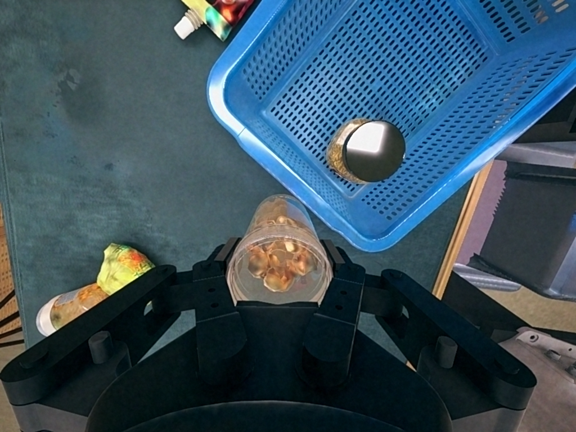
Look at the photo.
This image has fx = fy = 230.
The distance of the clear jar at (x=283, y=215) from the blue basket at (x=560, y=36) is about 37.2 cm.
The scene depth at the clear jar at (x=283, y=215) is 14.6 cm.
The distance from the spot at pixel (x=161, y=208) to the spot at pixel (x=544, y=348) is 70.1 cm.
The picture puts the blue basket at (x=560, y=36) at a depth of 25.2 cm.
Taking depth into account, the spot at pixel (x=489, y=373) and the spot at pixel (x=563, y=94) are 31.8 cm apart.
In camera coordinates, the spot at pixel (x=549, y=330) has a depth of 42.9 cm.
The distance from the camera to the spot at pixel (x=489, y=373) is 6.0 cm.
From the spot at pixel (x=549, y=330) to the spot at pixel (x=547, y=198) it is 24.7 cm.
